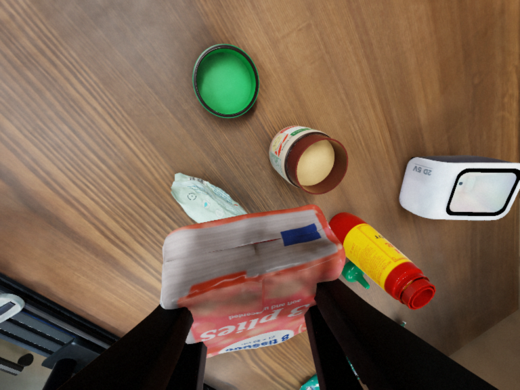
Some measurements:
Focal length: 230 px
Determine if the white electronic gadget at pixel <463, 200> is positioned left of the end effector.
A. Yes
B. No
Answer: B
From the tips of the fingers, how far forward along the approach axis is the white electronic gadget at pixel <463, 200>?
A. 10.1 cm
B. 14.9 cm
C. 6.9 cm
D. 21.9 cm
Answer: D
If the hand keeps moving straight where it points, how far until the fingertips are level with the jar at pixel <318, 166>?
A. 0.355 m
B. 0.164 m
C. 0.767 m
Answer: B
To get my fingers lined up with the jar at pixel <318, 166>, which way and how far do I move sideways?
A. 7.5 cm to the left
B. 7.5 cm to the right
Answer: B
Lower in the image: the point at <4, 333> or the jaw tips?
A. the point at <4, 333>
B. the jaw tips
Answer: A
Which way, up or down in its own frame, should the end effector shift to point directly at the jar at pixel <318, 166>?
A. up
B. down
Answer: B
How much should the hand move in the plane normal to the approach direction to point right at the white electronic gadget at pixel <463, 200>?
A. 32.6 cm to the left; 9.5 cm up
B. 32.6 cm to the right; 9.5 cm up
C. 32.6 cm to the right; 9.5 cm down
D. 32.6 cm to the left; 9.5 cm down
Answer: C
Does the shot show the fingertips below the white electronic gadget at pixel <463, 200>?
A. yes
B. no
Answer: A
